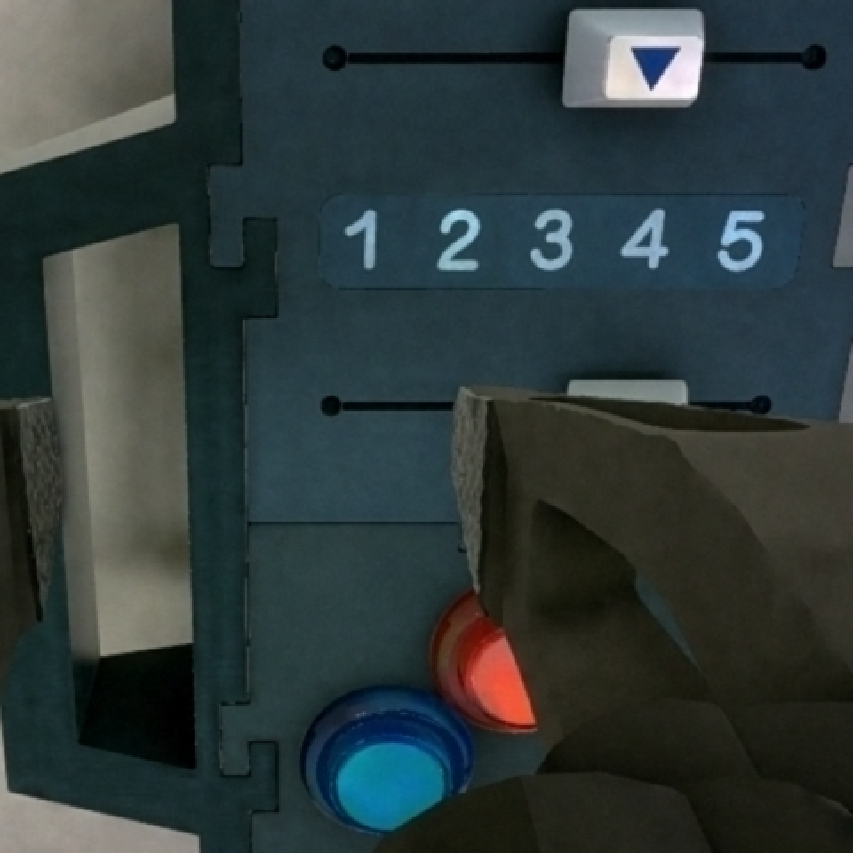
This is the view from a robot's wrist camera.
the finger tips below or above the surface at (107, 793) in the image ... above
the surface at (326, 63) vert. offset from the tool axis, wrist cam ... up: 3.7 cm
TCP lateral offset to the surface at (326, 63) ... right: 1.0 cm
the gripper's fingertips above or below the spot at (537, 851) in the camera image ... above
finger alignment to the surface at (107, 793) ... left: 3.1 cm, down: 9.9 cm
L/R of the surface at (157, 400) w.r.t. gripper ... left
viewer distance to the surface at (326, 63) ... 18.3 cm
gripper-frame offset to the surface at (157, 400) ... left: 2.8 cm, down: 5.1 cm, forward: 15.0 cm
